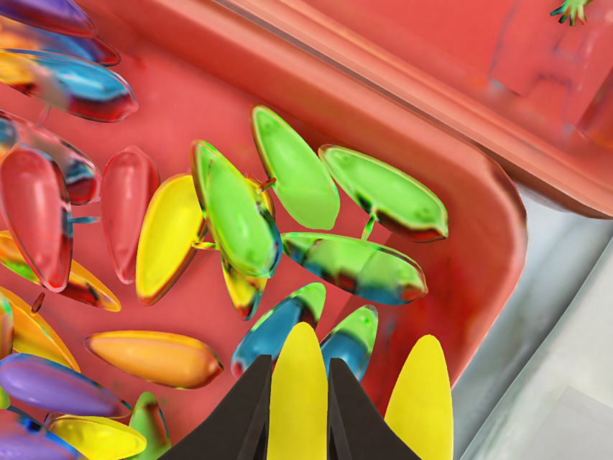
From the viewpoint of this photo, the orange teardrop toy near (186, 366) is 18 centimetres away.
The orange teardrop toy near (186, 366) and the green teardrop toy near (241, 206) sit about 7 centimetres from each other.
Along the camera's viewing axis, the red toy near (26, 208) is 16 centimetres out.
